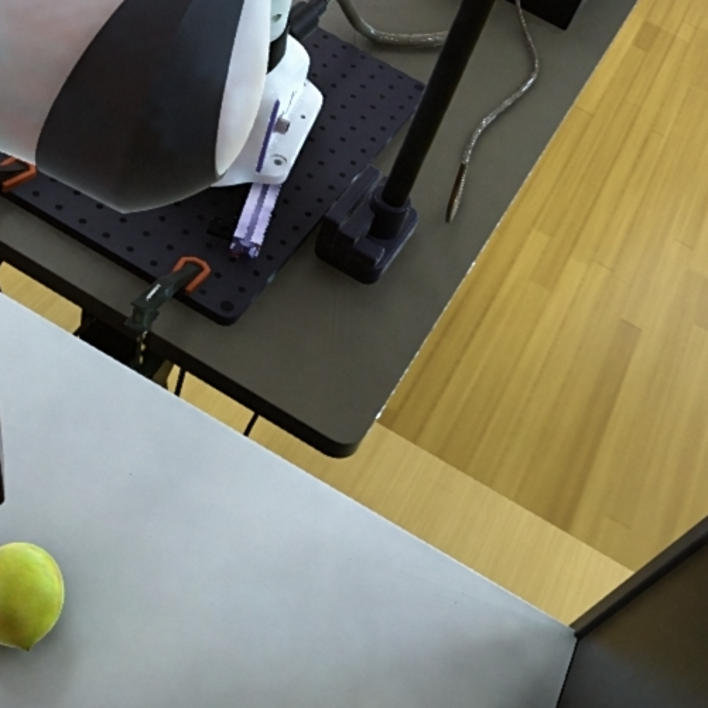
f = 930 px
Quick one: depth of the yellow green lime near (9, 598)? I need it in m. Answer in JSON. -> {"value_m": 0.53}
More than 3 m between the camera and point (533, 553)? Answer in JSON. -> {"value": false}
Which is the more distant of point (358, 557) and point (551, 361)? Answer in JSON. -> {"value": "point (551, 361)"}
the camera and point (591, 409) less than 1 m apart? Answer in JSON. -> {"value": false}
